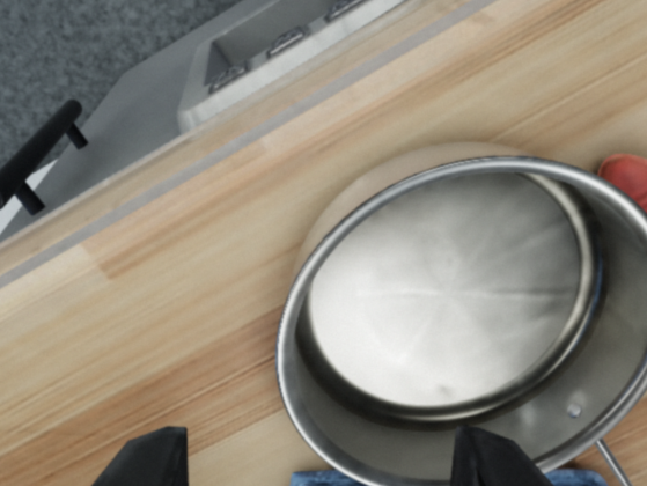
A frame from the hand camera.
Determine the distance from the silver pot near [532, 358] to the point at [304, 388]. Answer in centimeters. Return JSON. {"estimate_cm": 7.3}
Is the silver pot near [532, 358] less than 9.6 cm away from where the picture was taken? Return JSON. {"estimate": false}
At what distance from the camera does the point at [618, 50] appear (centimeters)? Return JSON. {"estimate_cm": 17.3}
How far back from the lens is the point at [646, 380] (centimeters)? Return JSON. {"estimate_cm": 18.1}
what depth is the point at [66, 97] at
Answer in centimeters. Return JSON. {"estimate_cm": 74.1}
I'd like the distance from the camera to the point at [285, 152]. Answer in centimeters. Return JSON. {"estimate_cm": 17.3}
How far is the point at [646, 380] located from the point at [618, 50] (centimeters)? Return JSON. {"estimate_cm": 8.5}
